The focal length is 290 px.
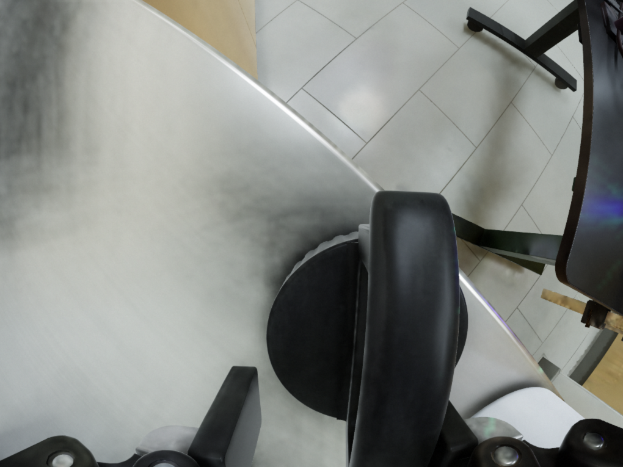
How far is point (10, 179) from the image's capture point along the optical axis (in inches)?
4.19

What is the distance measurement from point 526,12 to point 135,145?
1762mm

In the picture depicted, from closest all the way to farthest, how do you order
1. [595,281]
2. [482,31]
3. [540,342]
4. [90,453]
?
1. [90,453]
2. [595,281]
3. [482,31]
4. [540,342]

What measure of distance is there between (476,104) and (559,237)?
0.667m

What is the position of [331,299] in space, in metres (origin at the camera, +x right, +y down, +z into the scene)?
(0.006, 0.020, 0.086)

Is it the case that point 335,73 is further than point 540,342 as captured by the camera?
No

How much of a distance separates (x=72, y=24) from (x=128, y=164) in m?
0.118

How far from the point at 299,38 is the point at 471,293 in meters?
1.108

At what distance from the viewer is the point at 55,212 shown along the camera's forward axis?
0.353 feet

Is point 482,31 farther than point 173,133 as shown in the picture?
Yes

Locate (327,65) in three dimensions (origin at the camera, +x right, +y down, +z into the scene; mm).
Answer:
(58, -605, 920)

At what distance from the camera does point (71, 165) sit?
4.16 inches

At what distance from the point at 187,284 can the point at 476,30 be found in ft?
4.539

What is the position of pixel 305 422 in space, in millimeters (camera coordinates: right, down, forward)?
(-3, 87, 113)

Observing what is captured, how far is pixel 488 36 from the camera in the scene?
892mm

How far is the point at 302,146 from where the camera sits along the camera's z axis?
0.342 feet

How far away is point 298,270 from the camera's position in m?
0.086

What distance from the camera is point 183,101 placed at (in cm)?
10.3

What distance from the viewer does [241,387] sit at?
0.201 feet

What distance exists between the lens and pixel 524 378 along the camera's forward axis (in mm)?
111

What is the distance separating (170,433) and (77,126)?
14.2 cm

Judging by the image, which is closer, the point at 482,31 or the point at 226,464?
the point at 226,464

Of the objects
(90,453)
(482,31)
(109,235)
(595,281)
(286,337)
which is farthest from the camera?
(482,31)
